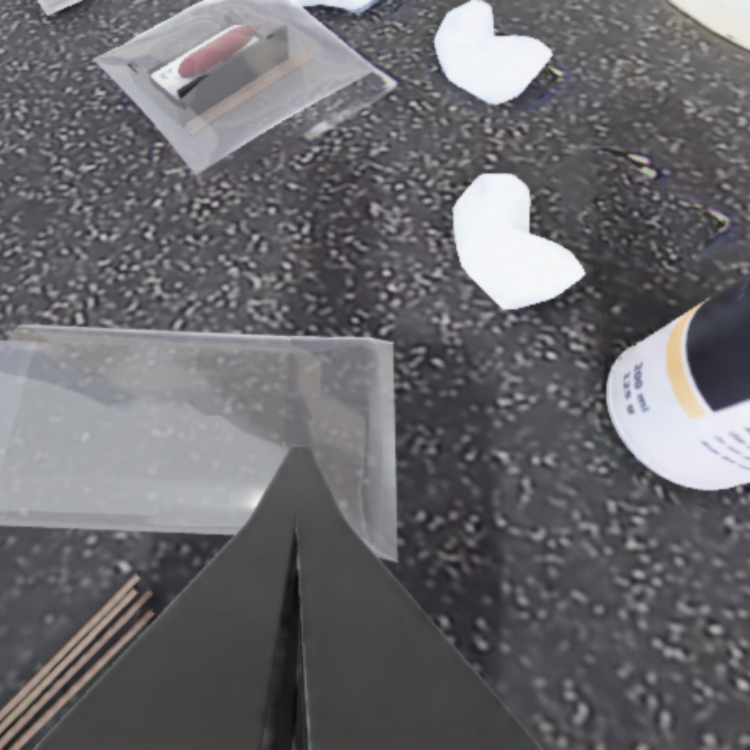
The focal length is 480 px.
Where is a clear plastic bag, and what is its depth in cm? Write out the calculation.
Location: (7, 446)
Edges: (152, 530), (168, 331)
Size in the image = √((168 - 152)² + (530 - 331)²) = 200 px
Actual size ≈ 5.9 cm
Depth = focal length · actual size / size in the image = 480 · 5.9 / 200 = 14.2 cm
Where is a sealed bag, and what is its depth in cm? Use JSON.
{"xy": [194, 94], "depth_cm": 19.2}
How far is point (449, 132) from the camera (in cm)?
20.9
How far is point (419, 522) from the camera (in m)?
0.150
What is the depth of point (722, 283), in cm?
18.4
